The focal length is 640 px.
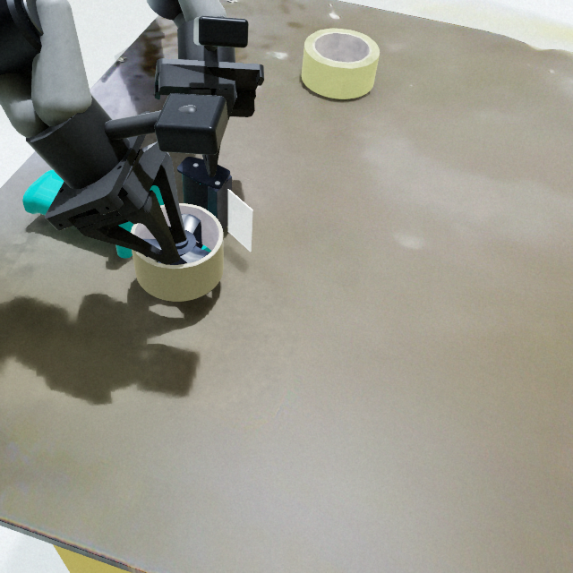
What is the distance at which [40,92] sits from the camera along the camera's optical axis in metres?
0.426

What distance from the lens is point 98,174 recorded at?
18.03 inches

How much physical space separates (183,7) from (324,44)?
0.324 metres

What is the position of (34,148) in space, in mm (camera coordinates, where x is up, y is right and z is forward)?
(97, -177, 450)

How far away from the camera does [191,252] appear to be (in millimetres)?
588

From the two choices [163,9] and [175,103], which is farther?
[163,9]

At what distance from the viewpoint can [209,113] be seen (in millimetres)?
432

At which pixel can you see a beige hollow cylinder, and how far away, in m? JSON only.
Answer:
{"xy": [191, 283], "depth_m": 0.582}

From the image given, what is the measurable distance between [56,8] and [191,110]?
0.106m

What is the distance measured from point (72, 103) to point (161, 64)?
187 mm

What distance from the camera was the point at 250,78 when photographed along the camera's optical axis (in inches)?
24.98

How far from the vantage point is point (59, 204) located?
46.6 cm

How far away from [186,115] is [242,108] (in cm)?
23.7

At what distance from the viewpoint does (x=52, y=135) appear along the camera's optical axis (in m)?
0.434

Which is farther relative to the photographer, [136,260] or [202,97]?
[136,260]

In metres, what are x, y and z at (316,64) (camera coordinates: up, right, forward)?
(0.291, 0.039, 0.845)

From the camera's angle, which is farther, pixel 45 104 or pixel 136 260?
pixel 136 260

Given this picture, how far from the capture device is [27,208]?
2.149 ft

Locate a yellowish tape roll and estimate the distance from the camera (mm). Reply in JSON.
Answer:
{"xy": [337, 58], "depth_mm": 919}
